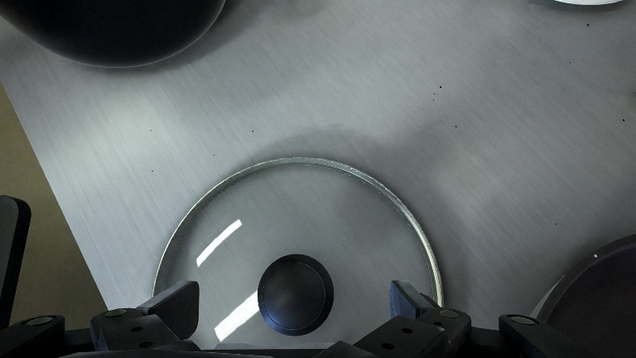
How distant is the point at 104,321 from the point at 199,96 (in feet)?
0.938

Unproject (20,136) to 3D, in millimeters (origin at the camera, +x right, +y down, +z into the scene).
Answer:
(-1314, -188, 1330)

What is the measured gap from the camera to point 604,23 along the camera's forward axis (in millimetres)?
365

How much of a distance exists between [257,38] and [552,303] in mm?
374

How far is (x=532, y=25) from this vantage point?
1.192 feet

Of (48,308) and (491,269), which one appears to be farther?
(48,308)

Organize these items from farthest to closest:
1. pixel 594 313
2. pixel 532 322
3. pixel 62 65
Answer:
pixel 62 65
pixel 594 313
pixel 532 322

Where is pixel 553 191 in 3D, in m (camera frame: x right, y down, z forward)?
(0.233, 0.012, 0.298)

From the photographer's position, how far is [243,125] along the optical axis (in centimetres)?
31.9

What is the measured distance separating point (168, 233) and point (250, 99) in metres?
0.159

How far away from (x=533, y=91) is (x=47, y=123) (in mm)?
527

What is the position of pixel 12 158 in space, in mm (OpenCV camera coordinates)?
(-1313, -87, 1297)

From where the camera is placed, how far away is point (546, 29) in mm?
361

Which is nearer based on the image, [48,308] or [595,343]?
[595,343]

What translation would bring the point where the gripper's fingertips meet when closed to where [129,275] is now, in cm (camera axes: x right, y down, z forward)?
(-15.9, 3.2, 12.3)

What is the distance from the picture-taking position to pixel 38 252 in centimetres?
117.5

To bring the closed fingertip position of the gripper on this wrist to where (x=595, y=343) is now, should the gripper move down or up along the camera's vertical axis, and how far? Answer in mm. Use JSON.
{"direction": "down", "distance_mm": 82}

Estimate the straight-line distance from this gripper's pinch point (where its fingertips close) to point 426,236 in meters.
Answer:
0.176

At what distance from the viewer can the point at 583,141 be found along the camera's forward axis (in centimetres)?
31.5

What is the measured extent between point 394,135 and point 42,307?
1452 millimetres

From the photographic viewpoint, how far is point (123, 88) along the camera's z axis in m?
0.333

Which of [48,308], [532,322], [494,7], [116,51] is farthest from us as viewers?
[48,308]

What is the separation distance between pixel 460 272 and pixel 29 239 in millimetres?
1573

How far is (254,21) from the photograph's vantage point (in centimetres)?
36.3

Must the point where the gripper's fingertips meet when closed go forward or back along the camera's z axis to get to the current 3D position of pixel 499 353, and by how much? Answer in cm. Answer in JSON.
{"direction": "back", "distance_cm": 6.7}

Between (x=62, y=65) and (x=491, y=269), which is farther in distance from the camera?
(x=62, y=65)

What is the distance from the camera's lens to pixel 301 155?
1.013 feet
